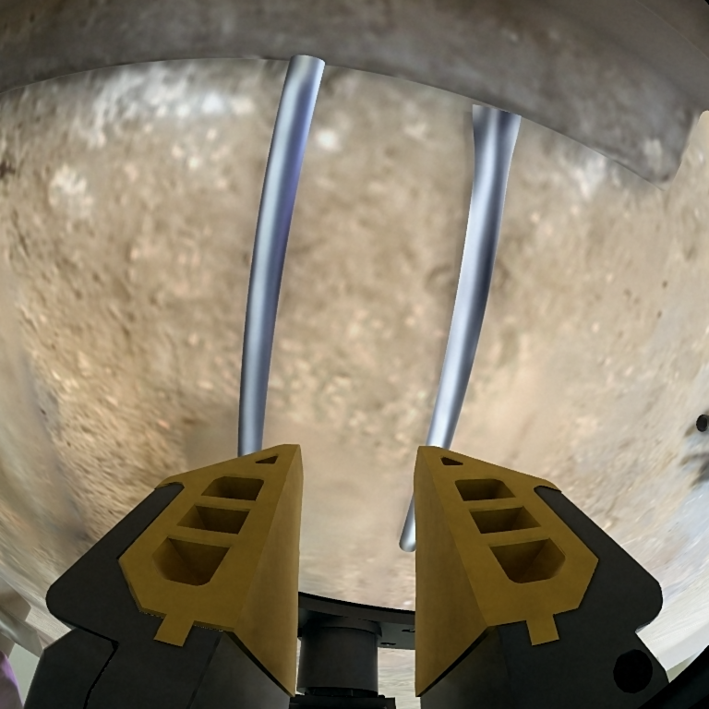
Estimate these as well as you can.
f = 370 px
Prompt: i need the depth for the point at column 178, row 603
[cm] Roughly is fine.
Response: 3

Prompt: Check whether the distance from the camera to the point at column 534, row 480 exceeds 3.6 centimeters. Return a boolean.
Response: true

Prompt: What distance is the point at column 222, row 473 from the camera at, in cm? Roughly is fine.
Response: 7

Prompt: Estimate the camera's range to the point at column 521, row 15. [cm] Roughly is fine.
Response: 7

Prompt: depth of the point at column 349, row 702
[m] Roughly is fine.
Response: 0.17

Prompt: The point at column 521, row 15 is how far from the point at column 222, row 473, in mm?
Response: 152

